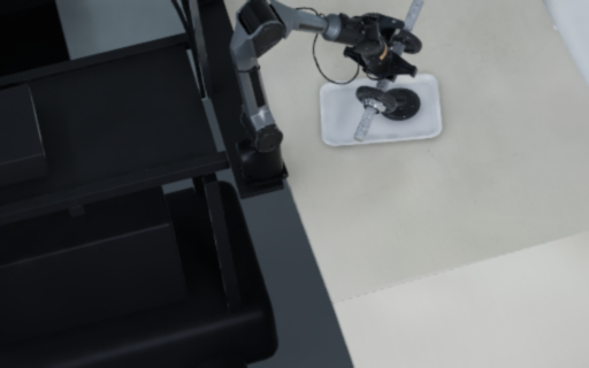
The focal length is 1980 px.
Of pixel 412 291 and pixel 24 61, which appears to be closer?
pixel 412 291

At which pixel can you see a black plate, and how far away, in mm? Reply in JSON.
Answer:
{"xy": [368, 90], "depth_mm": 4264}

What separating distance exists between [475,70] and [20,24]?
1.302m

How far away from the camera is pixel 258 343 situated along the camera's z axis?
187.49 inches

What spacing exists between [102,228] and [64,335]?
1.054 ft

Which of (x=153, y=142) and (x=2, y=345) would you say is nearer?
(x=153, y=142)

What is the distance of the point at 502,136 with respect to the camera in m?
4.318

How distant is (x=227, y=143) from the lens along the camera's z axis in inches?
170.83

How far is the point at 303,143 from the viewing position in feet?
14.312

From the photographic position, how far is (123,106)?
176.36 inches

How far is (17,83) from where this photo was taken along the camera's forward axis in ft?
14.953

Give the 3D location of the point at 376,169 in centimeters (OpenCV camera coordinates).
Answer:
(17.8, -3.1, 428.8)

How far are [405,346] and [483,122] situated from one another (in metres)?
0.637

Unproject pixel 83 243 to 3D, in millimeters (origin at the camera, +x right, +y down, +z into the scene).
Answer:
(-482, 135, 4523)

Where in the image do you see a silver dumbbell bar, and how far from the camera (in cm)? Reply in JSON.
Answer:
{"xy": [369, 114], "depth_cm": 427.9}

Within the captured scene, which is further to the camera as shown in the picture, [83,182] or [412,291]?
[83,182]

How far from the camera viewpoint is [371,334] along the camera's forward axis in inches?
156.94

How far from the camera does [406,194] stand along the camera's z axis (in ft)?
13.877

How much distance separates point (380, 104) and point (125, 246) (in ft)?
2.335
